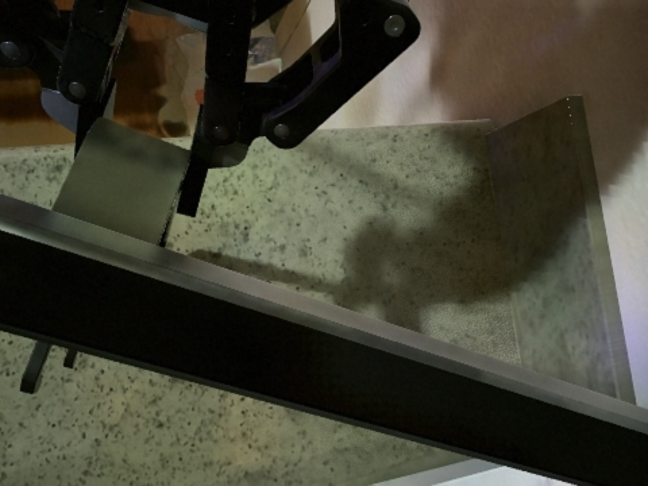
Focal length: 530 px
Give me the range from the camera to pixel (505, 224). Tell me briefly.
Pixel (505, 224) sits 0.490 meters from the camera.
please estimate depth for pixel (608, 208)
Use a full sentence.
Judging by eye, pixel (608, 208) is 0.402 meters from the camera.
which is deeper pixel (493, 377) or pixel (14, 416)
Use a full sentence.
In terms of distance to the camera, between pixel (493, 377) and pixel (14, 416) the larger belongs to pixel (14, 416).
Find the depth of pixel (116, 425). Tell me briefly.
Pixel (116, 425) appears at a camera distance of 0.381 meters.
